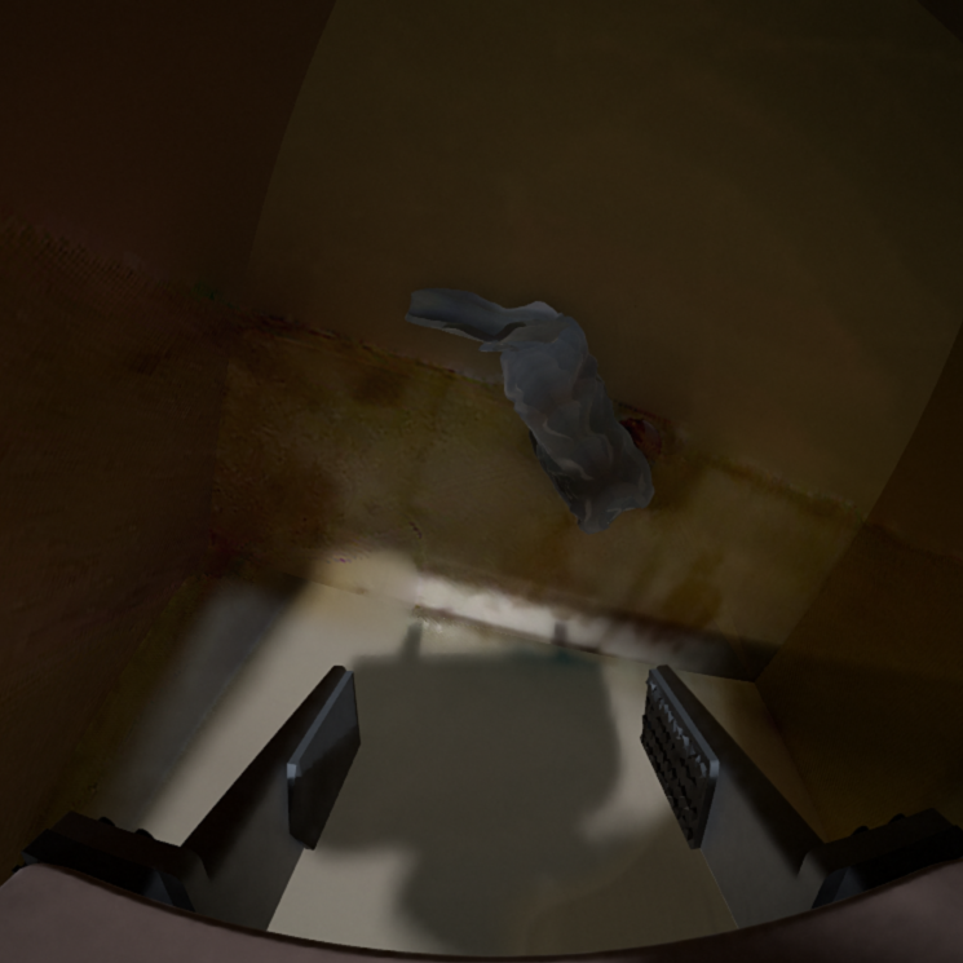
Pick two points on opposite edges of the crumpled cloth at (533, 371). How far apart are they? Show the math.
Physical span: about 13.4 cm
Endpoints: (466, 290), (645, 506)
Span in the image = sqrt((645 - 466)^2 + (506 - 290)^2) = 281 px
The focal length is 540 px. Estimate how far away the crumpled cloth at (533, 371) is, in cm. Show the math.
Depth = focal length * physical span / span in the image = 540 * 13.4 / 281 = 25.8 cm
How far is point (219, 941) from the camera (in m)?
0.04
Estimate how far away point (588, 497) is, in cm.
25.5
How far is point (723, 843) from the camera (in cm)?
8.4
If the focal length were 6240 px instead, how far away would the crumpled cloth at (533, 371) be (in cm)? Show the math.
Depth = focal length * physical span / span in the image = 6240 * 13.4 / 281 = 297.6 cm
